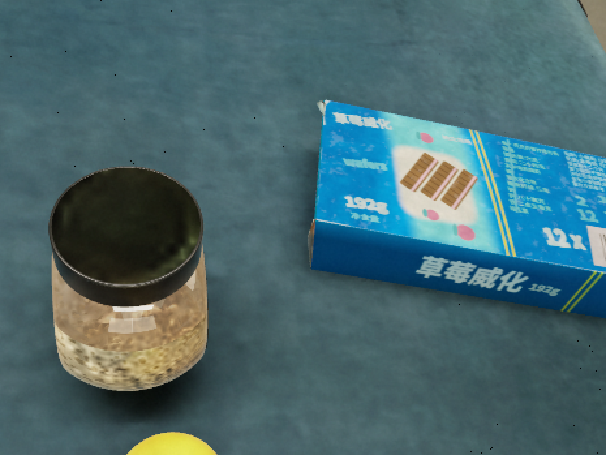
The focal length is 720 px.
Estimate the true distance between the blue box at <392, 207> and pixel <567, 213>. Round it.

Just about 11 centimetres.

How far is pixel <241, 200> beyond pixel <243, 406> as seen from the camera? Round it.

Something like 8 centimetres.

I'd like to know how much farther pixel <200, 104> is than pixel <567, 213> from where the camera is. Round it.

It's 7 centimetres deeper.

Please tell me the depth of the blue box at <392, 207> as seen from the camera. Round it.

It's roughly 41 centimetres from the lens.

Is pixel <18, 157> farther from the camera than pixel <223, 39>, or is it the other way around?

Pixel <223, 39>, by depth.

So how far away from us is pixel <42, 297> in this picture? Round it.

The depth is 39 centimetres.

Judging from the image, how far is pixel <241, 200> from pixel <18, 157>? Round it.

I'd say 14 centimetres.

